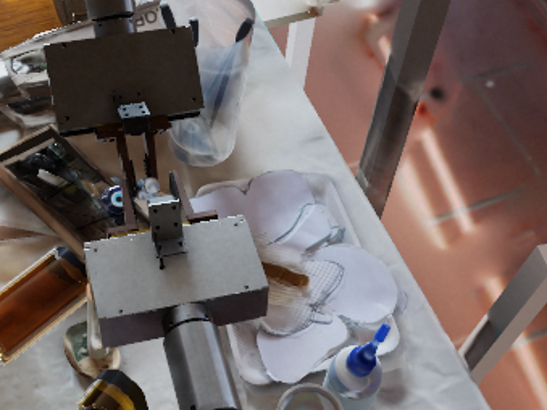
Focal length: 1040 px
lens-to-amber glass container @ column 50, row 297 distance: 1.20 m
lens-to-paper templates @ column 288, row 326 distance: 1.26 m
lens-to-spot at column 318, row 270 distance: 1.31 m
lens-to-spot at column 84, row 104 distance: 1.00 m
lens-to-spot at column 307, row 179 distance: 1.39 m
